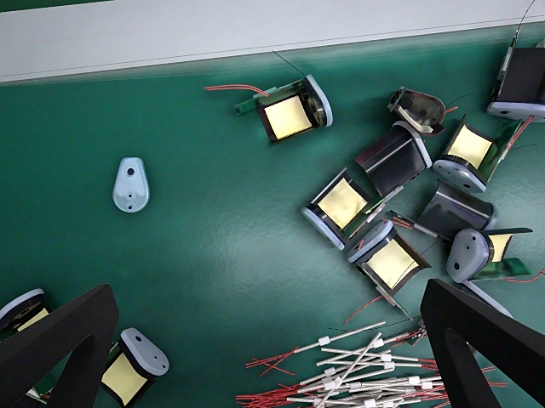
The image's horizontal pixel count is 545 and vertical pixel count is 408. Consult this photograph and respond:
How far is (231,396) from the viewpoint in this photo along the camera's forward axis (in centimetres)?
21.3

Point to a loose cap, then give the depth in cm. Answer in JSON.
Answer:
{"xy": [134, 182], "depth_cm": 21.7}

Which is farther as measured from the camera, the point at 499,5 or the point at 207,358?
the point at 499,5

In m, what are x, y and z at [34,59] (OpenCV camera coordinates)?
(-0.161, -0.098, 0.225)

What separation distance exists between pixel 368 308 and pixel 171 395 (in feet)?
0.45

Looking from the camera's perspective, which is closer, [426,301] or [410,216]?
[426,301]

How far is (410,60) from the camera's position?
231 mm

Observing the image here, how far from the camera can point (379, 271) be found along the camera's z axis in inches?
8.54

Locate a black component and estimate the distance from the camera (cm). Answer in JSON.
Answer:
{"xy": [386, 171], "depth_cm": 20.7}

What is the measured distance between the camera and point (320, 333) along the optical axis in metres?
0.22

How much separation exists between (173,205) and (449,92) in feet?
0.67

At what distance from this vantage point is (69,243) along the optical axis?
21.8 cm

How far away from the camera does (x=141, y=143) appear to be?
0.22m

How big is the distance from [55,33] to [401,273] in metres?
0.28

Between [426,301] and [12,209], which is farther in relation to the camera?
[12,209]

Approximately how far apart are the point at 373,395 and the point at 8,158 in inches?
11.14

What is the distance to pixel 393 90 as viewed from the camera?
0.23 metres

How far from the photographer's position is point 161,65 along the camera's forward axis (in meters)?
0.23

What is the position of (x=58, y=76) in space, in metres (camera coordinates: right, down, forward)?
(-0.144, -0.086, 0.225)
